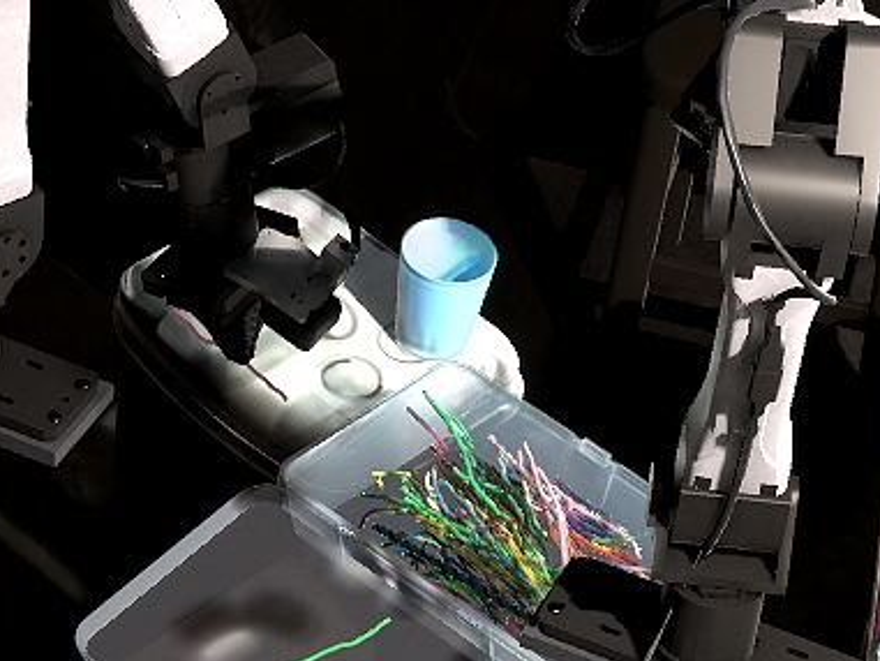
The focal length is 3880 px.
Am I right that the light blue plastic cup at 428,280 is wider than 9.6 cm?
No.
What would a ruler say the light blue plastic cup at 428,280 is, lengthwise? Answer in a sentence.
The estimated length of the light blue plastic cup at 428,280 is 11 cm.
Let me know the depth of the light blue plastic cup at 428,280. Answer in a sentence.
The camera is separated from the light blue plastic cup at 428,280 by 286 cm.
